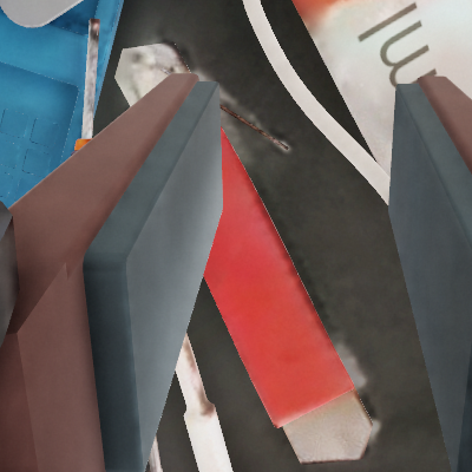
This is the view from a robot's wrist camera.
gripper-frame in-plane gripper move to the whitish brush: 28 mm to the left, 88 mm down
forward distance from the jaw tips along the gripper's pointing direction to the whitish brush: 62 mm
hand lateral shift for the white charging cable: 4 mm to the right
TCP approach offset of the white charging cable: 50 mm
